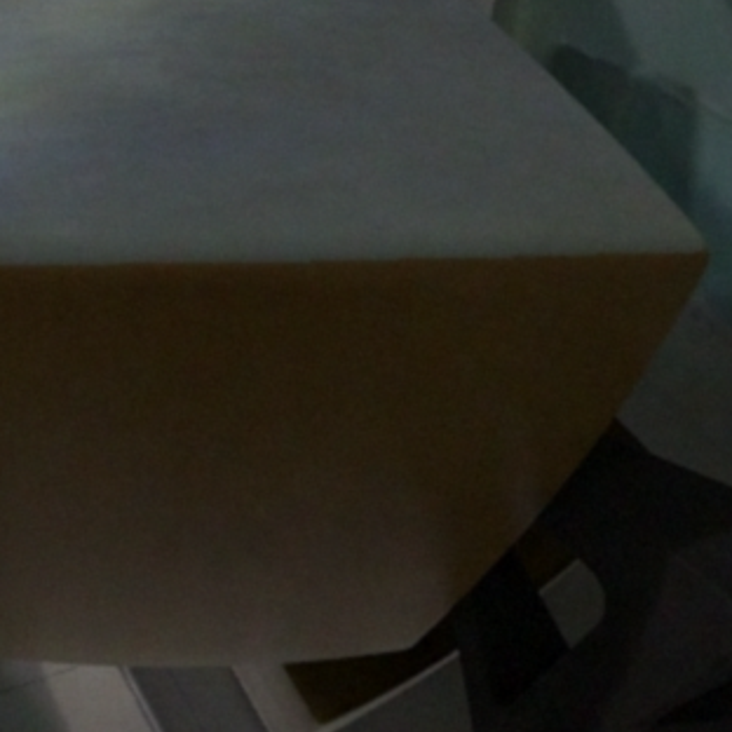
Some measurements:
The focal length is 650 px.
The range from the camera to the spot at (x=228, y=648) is 0.11 m.
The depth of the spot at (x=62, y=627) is 0.09 m.
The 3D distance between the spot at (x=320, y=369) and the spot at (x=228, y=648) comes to 0.08 m.
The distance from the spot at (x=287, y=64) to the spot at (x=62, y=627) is 0.09 m.
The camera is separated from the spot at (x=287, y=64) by 0.06 m.
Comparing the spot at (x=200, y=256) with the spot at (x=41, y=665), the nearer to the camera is the spot at (x=200, y=256).
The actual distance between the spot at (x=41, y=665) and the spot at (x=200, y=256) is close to 1.17 m.
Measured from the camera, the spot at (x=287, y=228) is 0.04 m away.
